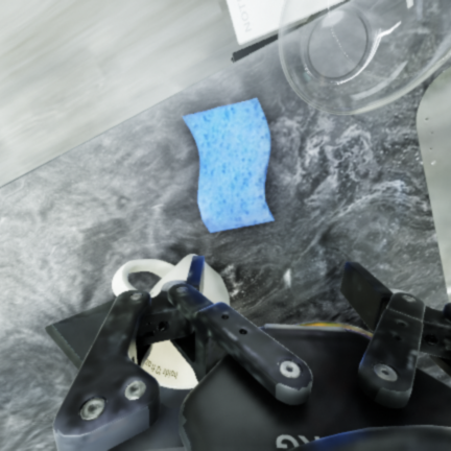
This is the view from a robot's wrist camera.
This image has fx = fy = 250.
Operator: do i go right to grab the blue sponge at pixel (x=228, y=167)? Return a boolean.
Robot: False
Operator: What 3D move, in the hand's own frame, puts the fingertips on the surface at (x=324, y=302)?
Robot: Right: 9.6 centimeters, down: 11.2 centimeters, forward: 12.4 centimeters.
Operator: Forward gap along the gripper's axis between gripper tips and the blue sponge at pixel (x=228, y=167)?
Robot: 9.3 centimeters.
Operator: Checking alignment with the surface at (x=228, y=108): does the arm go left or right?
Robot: Left.
